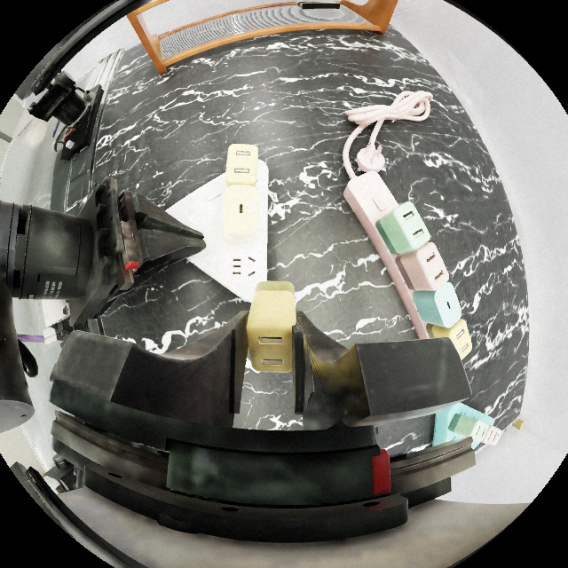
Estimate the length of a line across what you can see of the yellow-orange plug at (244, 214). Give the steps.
True span ≈ 2.7 cm
Edges: (223, 214), (258, 214)
Span in the image = 258 - 223 = 35 px
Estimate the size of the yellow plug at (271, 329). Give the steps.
True span ≈ 5.7 cm
Edges: (271, 281), (271, 371)
Span in the image = 371 - 281 = 90 px
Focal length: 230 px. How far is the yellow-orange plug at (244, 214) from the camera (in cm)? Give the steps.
Distance = focal length * true span / span in the image = 230 * 2.7 / 35 = 17.7 cm
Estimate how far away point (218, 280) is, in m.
0.208
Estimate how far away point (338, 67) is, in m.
0.255
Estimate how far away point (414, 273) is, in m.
0.193
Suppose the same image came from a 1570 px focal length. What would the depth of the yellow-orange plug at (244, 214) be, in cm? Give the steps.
Distance = focal length * true span / span in the image = 1570 * 2.7 / 35 = 121.1 cm
